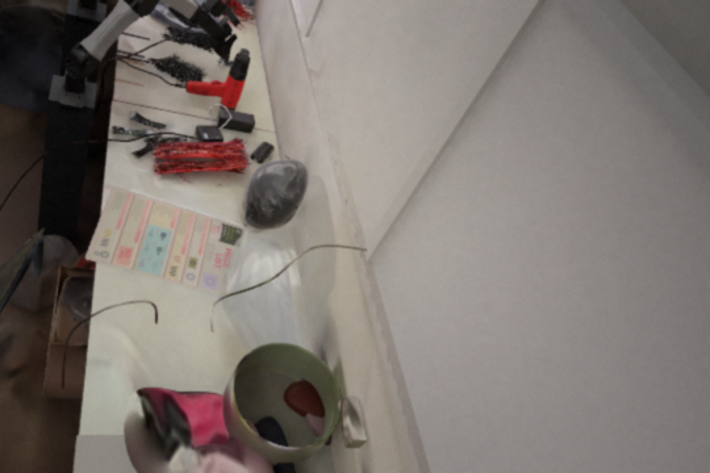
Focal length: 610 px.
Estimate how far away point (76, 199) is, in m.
2.319
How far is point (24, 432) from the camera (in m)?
2.000
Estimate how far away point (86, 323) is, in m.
1.968
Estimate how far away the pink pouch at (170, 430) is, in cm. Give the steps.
Physical span ≈ 23.0 cm
Edges: (123, 430), (227, 430)
Apparent span = 227 − 123 = 104 px
Distance = focal length × physical span / apparent span = 610 × 23.0 / 104 = 134.9 cm
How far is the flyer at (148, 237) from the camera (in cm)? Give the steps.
Physical span ≈ 37.2 cm
Edges: (98, 222), (225, 262)
Apparent span = √((225 − 98)² + (262 − 222)²) = 133 px
Distance = focal length × physical span / apparent span = 610 × 37.2 / 133 = 170.6 cm
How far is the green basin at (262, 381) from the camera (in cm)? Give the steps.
Physical span ≈ 28.1 cm
Edges: (235, 368), (329, 436)
Apparent span = √((329 − 235)² + (436 − 368)²) = 116 px
Distance = focal length × physical span / apparent span = 610 × 28.1 / 116 = 147.8 cm
